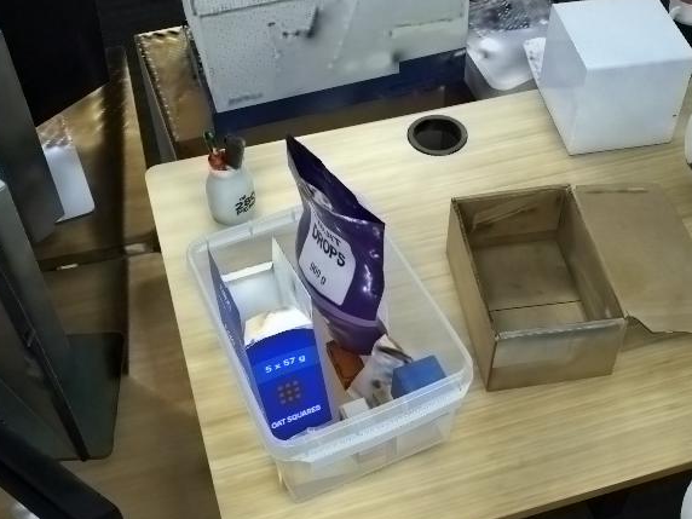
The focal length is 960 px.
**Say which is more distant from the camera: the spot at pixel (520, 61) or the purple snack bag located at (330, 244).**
spot at pixel (520, 61)

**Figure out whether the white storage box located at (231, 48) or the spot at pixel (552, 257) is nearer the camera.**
spot at pixel (552, 257)

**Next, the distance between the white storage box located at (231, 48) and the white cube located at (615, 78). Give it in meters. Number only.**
0.66

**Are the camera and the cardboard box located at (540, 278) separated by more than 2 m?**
no

